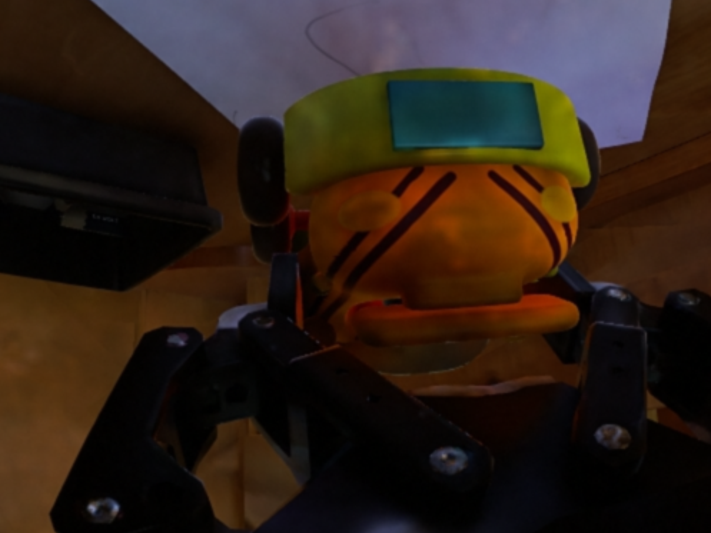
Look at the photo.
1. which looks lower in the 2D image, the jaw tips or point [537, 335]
point [537, 335]
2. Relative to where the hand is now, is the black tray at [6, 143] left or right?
left
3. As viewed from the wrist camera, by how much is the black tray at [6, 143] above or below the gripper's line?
up: 26 mm
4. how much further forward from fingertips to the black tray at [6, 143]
~75 mm
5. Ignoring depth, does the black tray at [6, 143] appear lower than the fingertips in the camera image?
no
